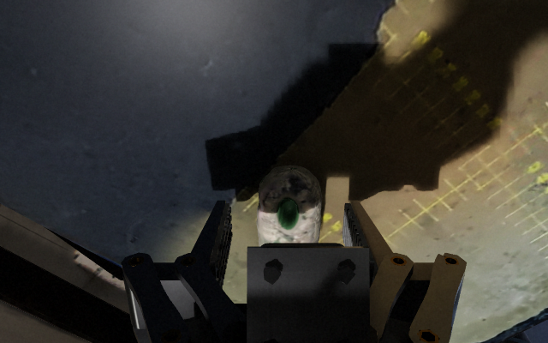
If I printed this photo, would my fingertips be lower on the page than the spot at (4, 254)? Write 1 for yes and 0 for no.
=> 0
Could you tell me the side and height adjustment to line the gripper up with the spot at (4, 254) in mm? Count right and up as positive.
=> (-192, -46)
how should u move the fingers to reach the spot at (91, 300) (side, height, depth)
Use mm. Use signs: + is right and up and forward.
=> (-144, -92, +39)
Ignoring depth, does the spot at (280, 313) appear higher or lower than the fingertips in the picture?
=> lower
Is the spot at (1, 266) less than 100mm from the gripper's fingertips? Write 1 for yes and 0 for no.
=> 0
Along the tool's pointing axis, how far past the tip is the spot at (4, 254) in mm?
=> 31
